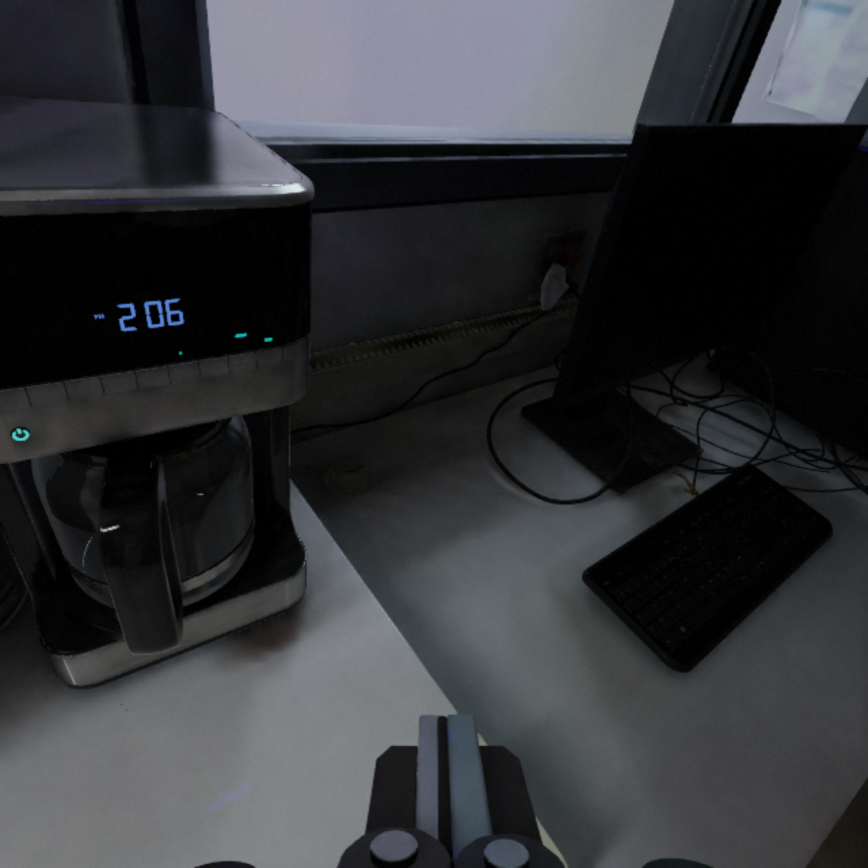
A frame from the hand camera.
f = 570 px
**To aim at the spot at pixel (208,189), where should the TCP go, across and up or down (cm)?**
left: 11.1 centimetres, then up: 18.8 centimetres

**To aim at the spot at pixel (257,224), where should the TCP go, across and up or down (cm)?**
left: 9.3 centimetres, then up: 17.8 centimetres

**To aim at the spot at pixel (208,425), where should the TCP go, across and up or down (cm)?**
left: 15.3 centimetres, then up: 8.2 centimetres

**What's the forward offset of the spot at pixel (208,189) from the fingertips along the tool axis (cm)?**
16.1 centimetres

